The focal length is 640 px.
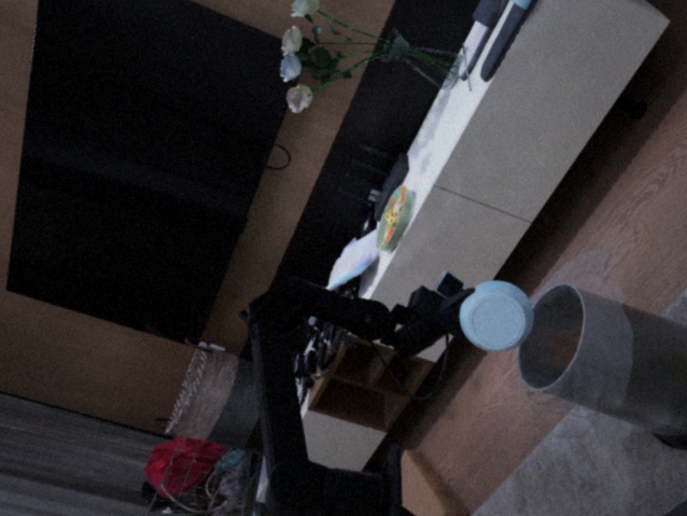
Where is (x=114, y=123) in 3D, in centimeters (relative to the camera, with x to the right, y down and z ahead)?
(-68.4, -40.2, 193.8)

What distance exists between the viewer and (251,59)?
5.916ft

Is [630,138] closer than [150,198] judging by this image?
Yes

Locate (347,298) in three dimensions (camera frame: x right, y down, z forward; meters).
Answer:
(0.007, 0.073, 1.142)

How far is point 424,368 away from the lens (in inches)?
79.33

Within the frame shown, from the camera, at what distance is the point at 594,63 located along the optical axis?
1433mm

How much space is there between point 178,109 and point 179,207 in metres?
0.344

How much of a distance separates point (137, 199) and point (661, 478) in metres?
1.679

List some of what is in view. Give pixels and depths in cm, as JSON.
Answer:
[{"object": "woven basket", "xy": [233, 399], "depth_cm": 226.0}, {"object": "white cabinet", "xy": [541, 94], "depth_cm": 148.2}, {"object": "glass vase", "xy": [435, 69], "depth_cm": 172.7}, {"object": "lined trash bin", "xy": [598, 337], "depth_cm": 94.4}, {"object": "light blue dish", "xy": [490, 326], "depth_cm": 98.3}]

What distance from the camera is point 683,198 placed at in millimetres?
1310

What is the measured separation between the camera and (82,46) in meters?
1.804

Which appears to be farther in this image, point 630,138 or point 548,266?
point 548,266

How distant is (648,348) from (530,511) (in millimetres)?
628

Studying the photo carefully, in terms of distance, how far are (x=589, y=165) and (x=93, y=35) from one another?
1401 millimetres

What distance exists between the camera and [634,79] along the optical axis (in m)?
1.645

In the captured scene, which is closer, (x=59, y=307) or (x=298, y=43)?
(x=298, y=43)

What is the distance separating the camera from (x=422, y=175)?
1759mm

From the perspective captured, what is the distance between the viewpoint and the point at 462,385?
2.005m
